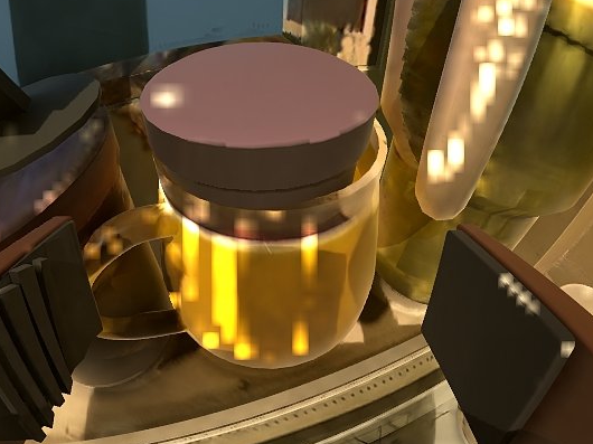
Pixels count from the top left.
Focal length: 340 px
need distance the spot at (253, 55) to the yellow mug @ (237, 312)
(in centimeters)
Estimated: 7.8 cm.
Estimate depth: the yellow mug @ (237, 312). (in centimeters)
10.2 cm or so.
Range to the spot at (54, 78), in centimeters?
Approximately 9.6 cm.
